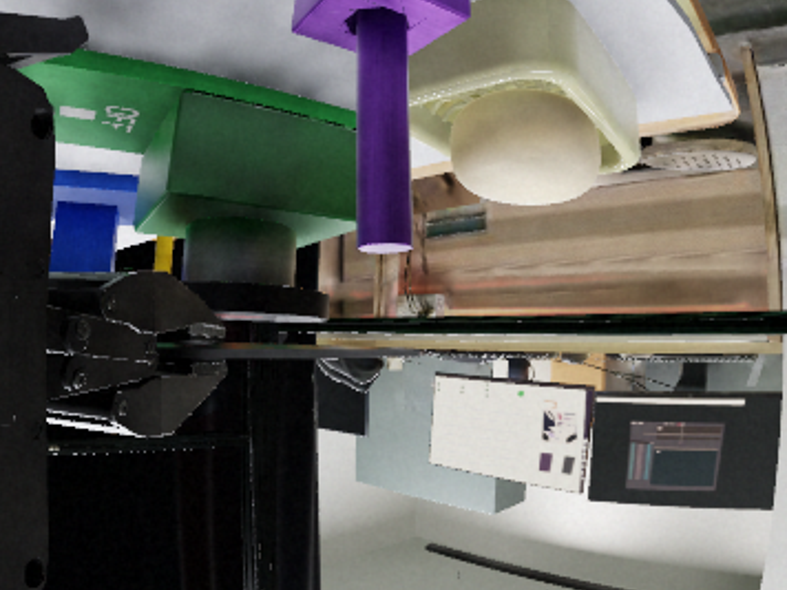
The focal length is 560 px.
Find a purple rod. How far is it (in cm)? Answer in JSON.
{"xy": [379, 120], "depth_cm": 14.1}
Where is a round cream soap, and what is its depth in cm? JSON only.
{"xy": [516, 142], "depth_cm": 20.4}
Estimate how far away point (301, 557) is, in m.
1.75
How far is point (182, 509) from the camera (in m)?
1.67
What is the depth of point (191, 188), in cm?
23.3
